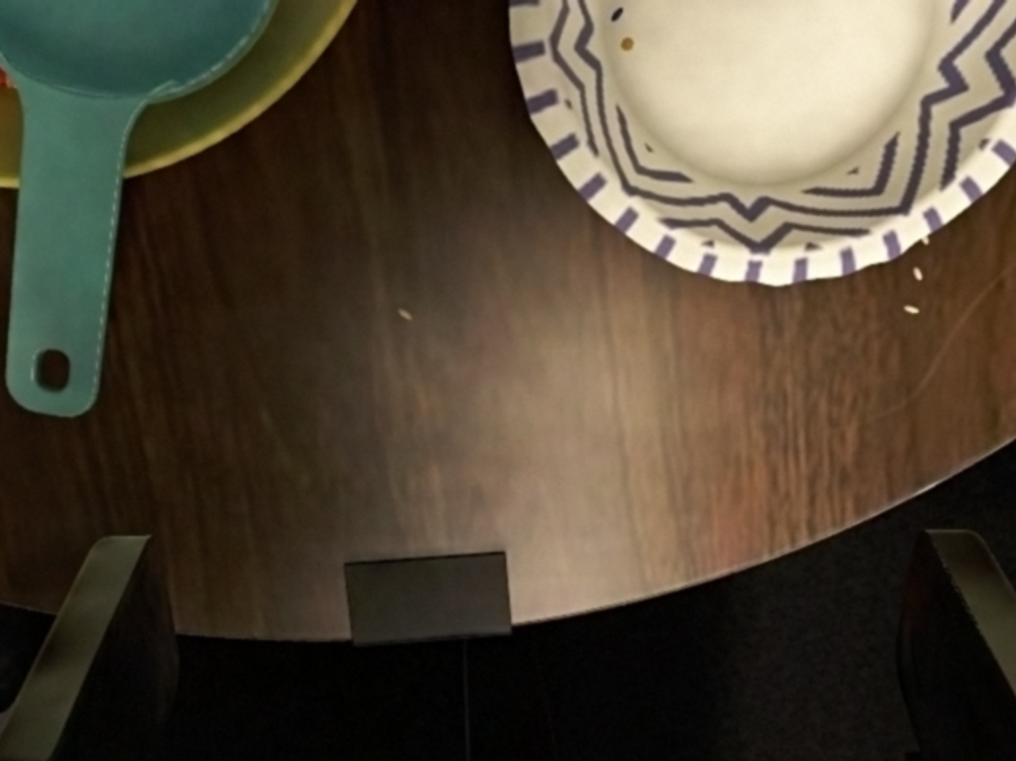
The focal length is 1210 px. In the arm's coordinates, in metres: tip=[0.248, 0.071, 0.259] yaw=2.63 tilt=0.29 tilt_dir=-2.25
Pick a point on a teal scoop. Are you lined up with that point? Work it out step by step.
Teal scoop: pixel (69, 164)
Going straight down, the gripper lands at: (482, 326)
Gap right in the picture ≈ -0.097 m
Gap up in the picture ≈ 0.046 m
Picture right, in the arm's axes = (cos(yaw), sin(yaw)) = (cos(2.63), sin(2.63)) = (-0.872, 0.490)
Picture up, in the arm's axes = (-sin(yaw), cos(yaw)) = (-0.490, -0.872)
Move = gap right * picture right + gap up * picture up = -0.097 * (-0.872, 0.490) + 0.046 * (-0.490, -0.872) = (0.062, -0.088) m
Goal = tip + move = (0.248, 0.071) + (0.062, -0.088) = (0.310, -0.017) m
Distance to move = sqrt(0.062^2 + (-0.088)^2) = 0.108 m
Lined up (within 0.02 m)? 0.108 >= 0.02, so no
